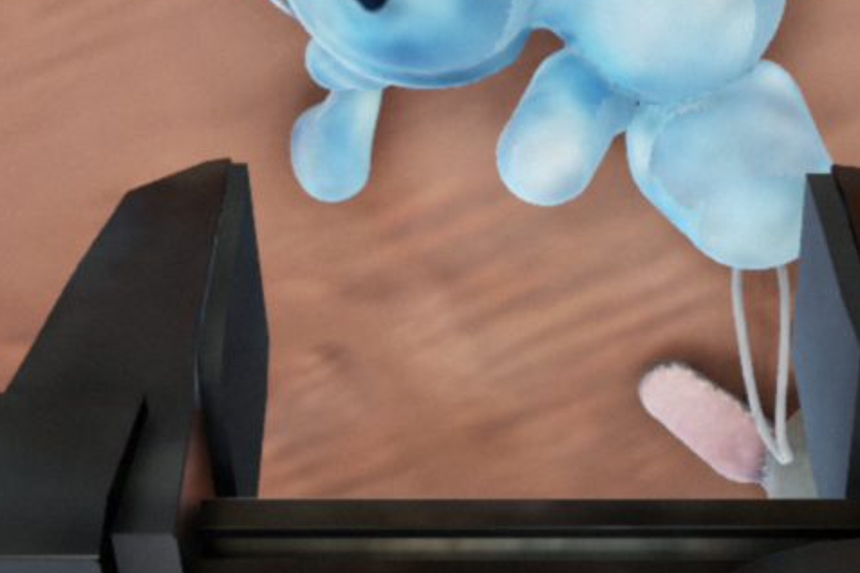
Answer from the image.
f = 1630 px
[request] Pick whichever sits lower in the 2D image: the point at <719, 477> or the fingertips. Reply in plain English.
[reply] The point at <719, 477> is lower in the 2D image.
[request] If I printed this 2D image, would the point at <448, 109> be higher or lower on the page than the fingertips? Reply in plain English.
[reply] The point at <448, 109> is higher in the 2D image.
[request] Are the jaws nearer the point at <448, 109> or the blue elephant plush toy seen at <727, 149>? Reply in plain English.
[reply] The blue elephant plush toy seen at <727, 149> — that one's closer.
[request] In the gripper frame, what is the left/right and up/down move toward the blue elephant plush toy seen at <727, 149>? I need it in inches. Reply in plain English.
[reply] The alignment correction needed for the blue elephant plush toy seen at <727, 149> in the end effector's frame is 0.9 inches right and 0.4 inches down.
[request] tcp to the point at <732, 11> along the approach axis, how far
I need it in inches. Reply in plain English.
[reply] 1.5 inches.
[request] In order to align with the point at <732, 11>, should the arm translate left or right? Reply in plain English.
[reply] My answer: right.
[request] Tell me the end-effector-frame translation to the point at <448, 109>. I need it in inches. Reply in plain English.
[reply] The hand-frame displacement from the fingertips to the point at <448, 109> is 0.6 inches left, 1.0 inches down and 2.7 inches forward.
